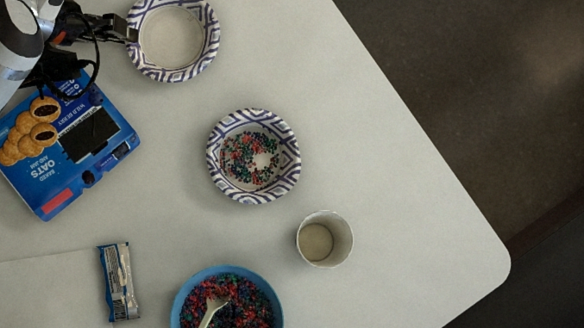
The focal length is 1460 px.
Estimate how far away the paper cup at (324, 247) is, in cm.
222.7
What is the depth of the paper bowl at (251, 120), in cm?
228.8
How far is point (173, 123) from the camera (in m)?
2.319
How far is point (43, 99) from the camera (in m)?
2.154
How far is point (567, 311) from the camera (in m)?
2.604
